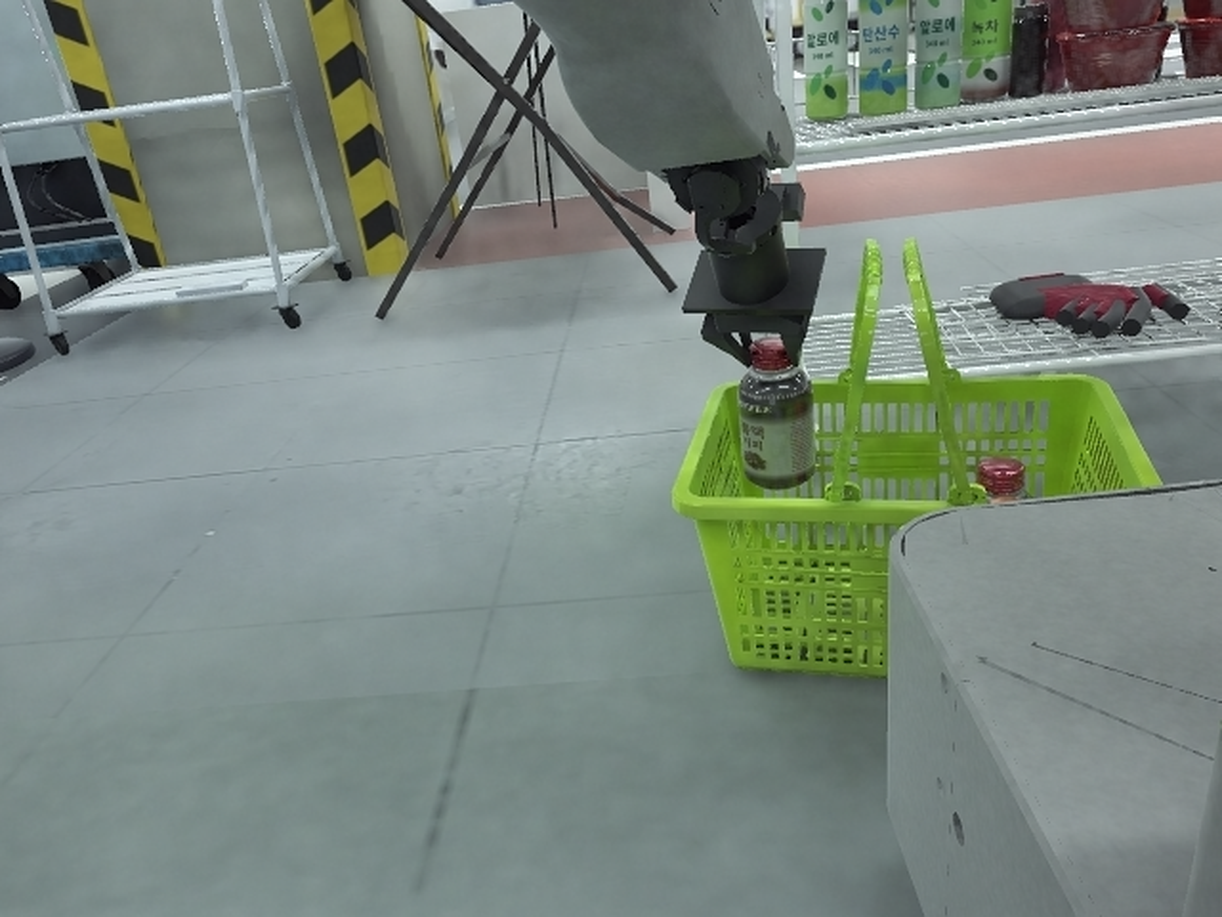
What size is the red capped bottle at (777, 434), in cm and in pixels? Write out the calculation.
Physical size ≈ 10.8 cm
Opposite edges: (773, 370), (782, 490)
Size in the image = √((782 − 773)² + (490 − 370)²) = 120 px
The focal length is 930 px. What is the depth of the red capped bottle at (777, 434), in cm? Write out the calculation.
Depth = focal length × physical size / size in the image = 930 × 10.8 / 120 = 83.7 cm
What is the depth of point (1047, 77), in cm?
111.9
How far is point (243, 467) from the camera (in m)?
1.35
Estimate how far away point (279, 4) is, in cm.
213.5
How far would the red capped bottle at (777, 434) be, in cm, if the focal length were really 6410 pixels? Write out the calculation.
Depth = focal length × physical size / size in the image = 6410 × 10.8 / 120 = 576.9 cm
